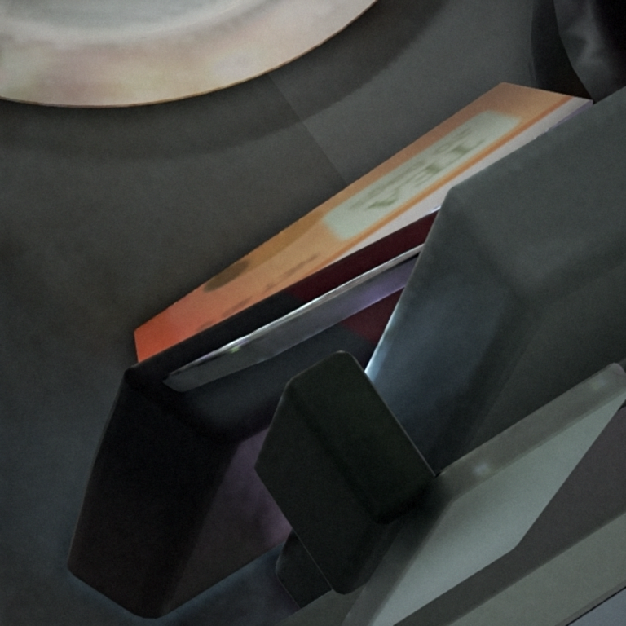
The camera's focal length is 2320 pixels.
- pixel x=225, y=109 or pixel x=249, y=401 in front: pixel x=249, y=401
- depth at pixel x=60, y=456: 63 cm
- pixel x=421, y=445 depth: 50 cm
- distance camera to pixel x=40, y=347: 64 cm
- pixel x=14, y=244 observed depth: 65 cm
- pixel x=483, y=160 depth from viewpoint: 58 cm
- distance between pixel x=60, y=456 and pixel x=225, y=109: 12 cm
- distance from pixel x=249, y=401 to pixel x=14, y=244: 16 cm
